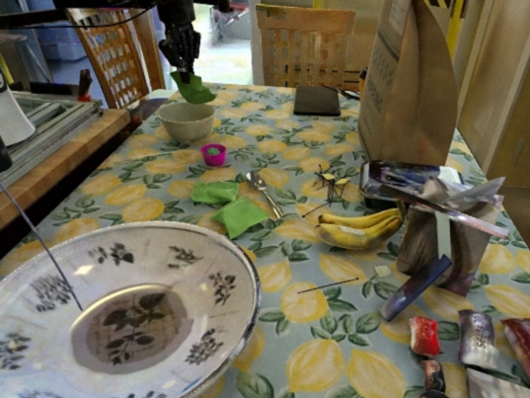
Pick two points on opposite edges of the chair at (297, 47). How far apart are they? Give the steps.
Real size ≈ 37.2 cm
Edges: (261, 45), (347, 50)
Apparent size = √((347 - 261)² + (50 - 45)²) = 86 px
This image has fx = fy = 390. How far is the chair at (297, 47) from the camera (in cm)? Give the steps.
Depth = focal length × real size / apparent size = 390 × 37.2 / 86 = 168.7 cm
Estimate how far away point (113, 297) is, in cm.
56.1
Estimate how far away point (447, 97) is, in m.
0.81
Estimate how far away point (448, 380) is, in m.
0.49
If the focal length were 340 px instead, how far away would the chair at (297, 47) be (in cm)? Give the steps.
Depth = focal length × real size / apparent size = 340 × 37.2 / 86 = 147.1 cm
